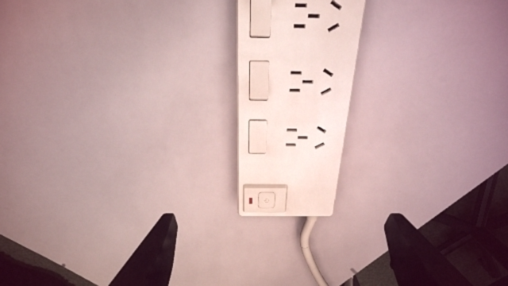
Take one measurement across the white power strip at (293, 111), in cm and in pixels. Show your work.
True size ≈ 8.7 cm
Endpoints: (236, 111), (349, 111)
Size in pixels = 349 - 236 = 113 px
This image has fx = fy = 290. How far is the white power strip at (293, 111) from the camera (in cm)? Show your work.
Depth = focal length * true size / size in pixels = 290 * 8.7 / 113 = 22.3 cm
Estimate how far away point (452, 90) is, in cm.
24.4
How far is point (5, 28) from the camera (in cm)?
21.8
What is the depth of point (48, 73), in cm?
23.2
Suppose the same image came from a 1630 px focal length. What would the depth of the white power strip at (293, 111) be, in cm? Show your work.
Depth = focal length * true size / size in pixels = 1630 * 8.7 / 113 = 125.5 cm
